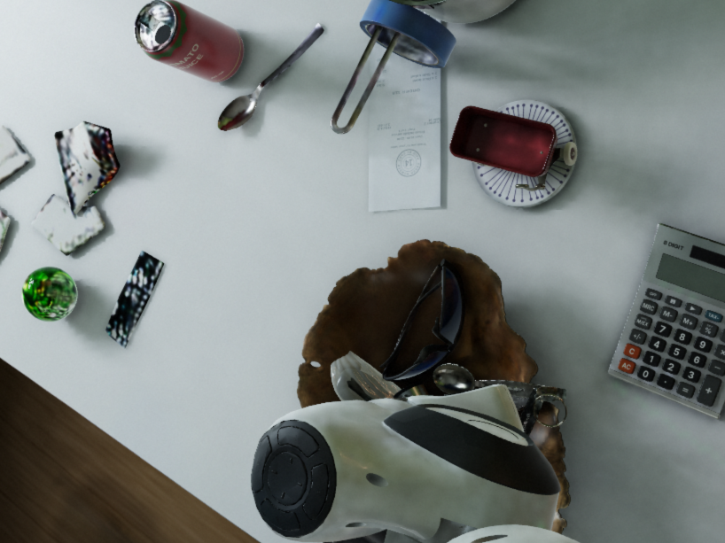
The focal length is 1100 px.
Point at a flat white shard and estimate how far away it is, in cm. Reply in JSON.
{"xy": [66, 231], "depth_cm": 132.3}
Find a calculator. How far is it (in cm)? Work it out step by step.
Location: (686, 304)
Opposite edges: (667, 398), (719, 242)
Span in the image = sqrt((719 - 667)^2 + (398 - 242)^2) = 164 px
True span ≈ 14.2 cm
Depth = focal length * true span / span in the image = 1100 * 14.2 / 164 = 95.2 cm
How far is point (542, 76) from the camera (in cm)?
105.1
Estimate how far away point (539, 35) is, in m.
1.056
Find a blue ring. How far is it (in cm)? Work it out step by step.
Location: (426, 35)
Opposite edges: (365, 10), (451, 53)
Span in the image = sqrt((451 - 365)^2 + (53 - 10)^2) = 96 px
True span ≈ 9.1 cm
Depth = focal length * true span / span in the image = 1100 * 9.1 / 96 = 104.3 cm
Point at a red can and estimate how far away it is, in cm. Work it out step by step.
Location: (213, 50)
Opposite edges: (136, 17), (240, 64)
Span in the image = sqrt((240 - 136)^2 + (64 - 17)^2) = 114 px
True span ≈ 12.7 cm
Depth = focal length * true span / span in the image = 1100 * 12.7 / 114 = 122.5 cm
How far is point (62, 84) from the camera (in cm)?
136.1
